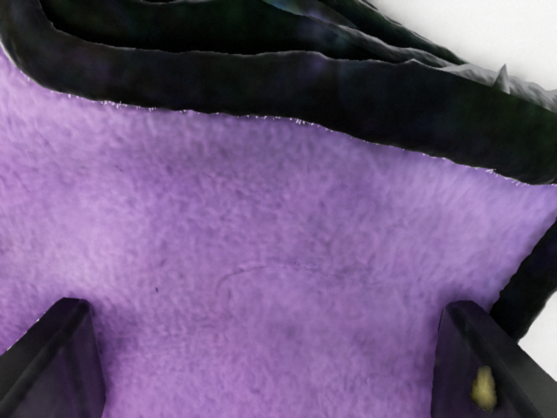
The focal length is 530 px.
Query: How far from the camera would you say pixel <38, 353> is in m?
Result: Maybe 0.075 m.
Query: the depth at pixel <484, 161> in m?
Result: I'd estimate 0.077 m.
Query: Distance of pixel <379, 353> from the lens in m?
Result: 0.094 m, roughly.
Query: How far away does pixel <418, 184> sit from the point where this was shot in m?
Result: I'd estimate 0.082 m.
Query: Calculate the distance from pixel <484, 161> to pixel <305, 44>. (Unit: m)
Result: Around 0.031 m, point to point.
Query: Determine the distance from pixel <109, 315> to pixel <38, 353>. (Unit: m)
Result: Close to 0.017 m.
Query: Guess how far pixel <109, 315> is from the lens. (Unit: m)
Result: I'd estimate 0.091 m.
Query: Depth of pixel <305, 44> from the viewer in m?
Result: The camera is 0.074 m from pixel <305, 44>.
